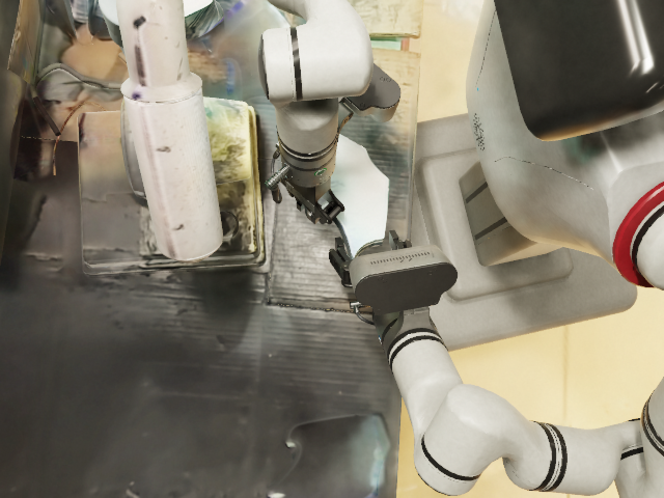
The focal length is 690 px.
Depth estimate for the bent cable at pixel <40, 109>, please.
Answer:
94.8 cm
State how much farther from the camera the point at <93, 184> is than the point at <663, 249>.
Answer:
40.2 cm
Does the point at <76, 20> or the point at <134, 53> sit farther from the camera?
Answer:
The point at <76, 20>
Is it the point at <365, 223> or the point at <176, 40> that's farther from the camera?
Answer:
The point at <365, 223>
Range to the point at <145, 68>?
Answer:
55.2 cm
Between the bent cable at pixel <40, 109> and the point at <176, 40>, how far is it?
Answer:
48.5 cm
